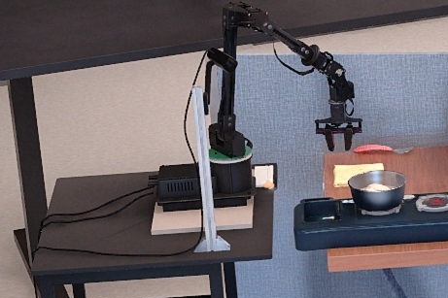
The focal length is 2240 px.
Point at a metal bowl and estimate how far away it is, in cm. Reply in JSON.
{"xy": [362, 196], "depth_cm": 440.0}
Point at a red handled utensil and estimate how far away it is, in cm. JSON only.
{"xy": [400, 150], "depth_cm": 487.5}
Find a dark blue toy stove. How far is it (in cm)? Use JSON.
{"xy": [340, 215], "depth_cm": 449.1}
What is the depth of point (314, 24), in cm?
579.6
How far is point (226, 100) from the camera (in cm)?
459.4
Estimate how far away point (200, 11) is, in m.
5.987
